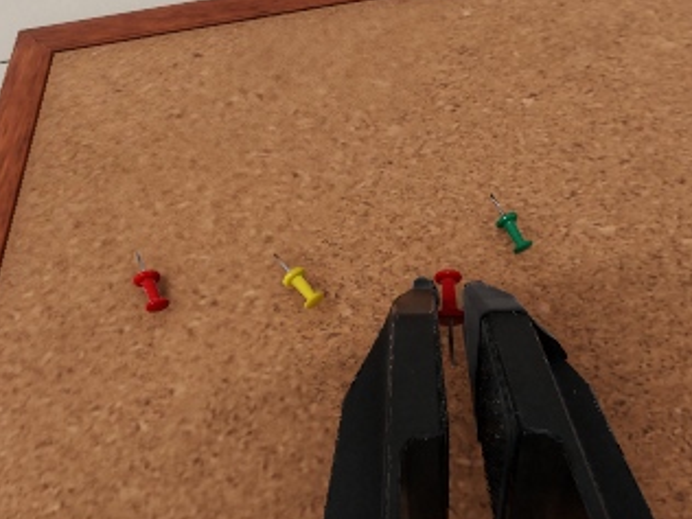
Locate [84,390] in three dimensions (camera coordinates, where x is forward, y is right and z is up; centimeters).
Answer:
(14.5, -7.6, -4.0)

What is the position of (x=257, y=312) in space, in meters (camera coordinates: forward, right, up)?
(0.144, -0.025, -0.017)

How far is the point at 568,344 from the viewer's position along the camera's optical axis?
118 millimetres

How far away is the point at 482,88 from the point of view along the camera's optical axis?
168 mm

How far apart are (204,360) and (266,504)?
4.6cm

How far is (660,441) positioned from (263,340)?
118mm

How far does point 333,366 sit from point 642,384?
0.090 meters

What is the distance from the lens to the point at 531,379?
0.188 feet

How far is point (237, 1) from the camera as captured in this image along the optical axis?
0.706 feet

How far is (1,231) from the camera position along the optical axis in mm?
178

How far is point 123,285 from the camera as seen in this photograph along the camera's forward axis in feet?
0.522

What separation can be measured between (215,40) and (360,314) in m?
0.151

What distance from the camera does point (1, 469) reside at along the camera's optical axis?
139 millimetres

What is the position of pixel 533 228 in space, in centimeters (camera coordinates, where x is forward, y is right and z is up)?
(13.7, 6.6, 1.1)

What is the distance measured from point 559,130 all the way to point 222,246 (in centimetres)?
13.1

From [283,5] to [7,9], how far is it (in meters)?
0.166

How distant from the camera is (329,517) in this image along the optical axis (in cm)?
5.3

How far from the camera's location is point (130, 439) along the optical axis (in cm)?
13.5
